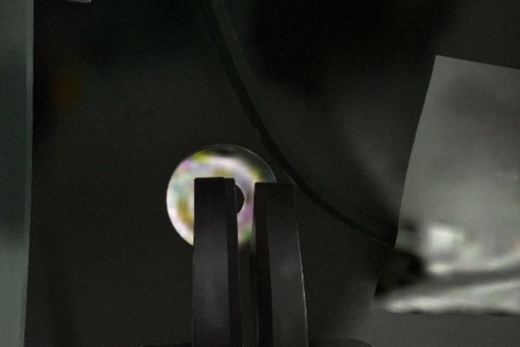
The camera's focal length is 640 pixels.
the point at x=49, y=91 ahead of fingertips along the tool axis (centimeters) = 2.0
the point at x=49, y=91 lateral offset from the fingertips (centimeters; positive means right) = -3.9
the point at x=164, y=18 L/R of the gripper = left
